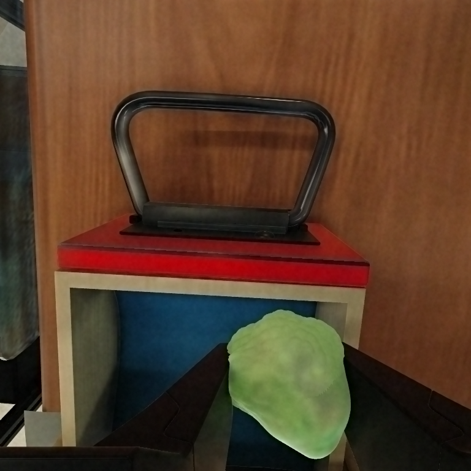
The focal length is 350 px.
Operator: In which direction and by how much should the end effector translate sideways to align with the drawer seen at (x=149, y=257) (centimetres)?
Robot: Left by 4.3 centimetres.
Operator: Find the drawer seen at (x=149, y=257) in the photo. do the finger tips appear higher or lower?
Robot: Lower.
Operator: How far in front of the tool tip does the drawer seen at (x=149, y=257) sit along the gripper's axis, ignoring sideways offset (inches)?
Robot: 1.0 inches.
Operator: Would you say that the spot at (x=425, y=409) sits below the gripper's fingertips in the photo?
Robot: Yes.
